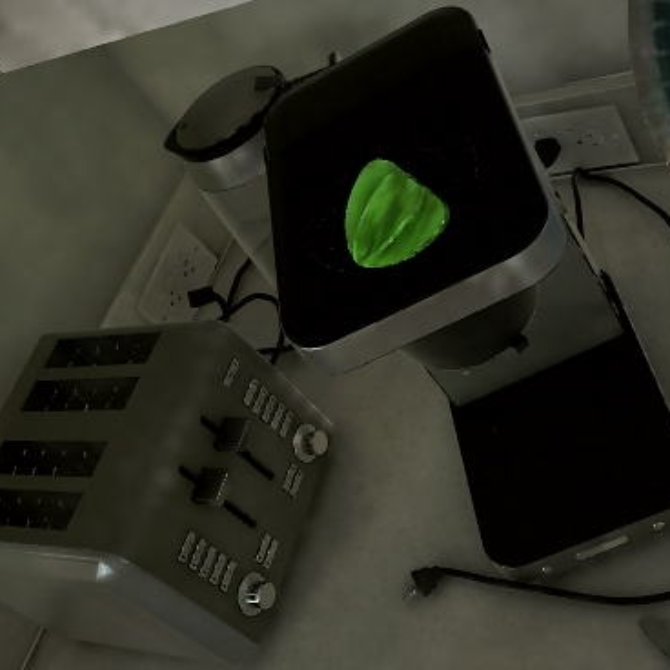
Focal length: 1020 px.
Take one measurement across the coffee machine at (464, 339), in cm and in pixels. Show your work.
True size ≈ 41.5 cm
Edge pixels: (324, 69), (582, 564)
Size in pixels = √((582 - 324)² + (564 - 69)²) = 558 px
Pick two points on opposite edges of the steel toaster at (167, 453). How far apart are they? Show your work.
True size ≈ 30.7 cm
Edge pixels: (20, 372), (300, 527)
Size in pixels = √((300 - 20)² + (527 - 372)²) = 320 px
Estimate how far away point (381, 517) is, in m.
0.925
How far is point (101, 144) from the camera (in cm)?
115.6
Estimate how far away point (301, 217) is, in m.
0.655
